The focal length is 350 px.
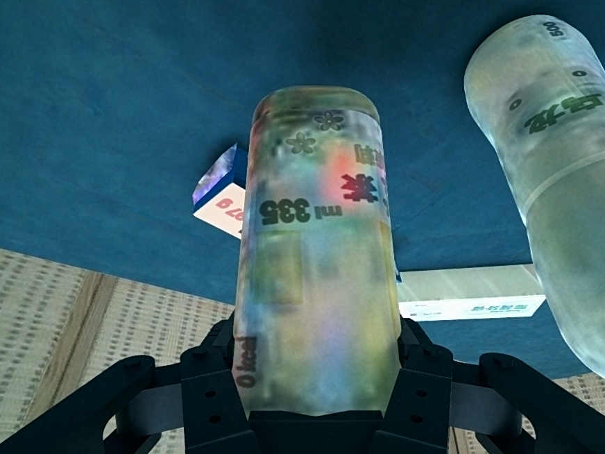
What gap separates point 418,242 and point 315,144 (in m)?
0.27

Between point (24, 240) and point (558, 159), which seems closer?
point (558, 159)

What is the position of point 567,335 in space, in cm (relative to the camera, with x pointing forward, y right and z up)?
(12.5, 9.5, -3.9)

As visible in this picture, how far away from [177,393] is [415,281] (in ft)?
1.16

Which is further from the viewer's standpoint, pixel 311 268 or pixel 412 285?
pixel 412 285

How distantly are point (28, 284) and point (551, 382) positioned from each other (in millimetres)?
821

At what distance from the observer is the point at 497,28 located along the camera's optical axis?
0.671 feet

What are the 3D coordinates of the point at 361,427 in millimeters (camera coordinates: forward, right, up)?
(76, 13, -44)

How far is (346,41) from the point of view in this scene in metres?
0.21

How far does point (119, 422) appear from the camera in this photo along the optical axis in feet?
0.33

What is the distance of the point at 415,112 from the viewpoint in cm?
25.0

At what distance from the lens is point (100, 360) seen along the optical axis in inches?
26.26

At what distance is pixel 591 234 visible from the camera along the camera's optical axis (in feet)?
0.39

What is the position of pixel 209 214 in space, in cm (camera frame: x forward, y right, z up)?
(28.0, -7.3, 1.0)

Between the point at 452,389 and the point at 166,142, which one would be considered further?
the point at 166,142

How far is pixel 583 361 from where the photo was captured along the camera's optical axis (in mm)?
124

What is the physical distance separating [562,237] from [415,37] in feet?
0.48

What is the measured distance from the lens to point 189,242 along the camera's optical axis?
386 mm

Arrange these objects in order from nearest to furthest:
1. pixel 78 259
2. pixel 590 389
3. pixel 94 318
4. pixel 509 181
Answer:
1. pixel 509 181
2. pixel 78 259
3. pixel 94 318
4. pixel 590 389

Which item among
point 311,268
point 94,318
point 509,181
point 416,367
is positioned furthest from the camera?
point 94,318

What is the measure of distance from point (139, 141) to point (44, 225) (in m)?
0.18

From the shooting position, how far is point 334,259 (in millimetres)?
121

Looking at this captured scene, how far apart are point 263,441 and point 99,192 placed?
0.32 metres
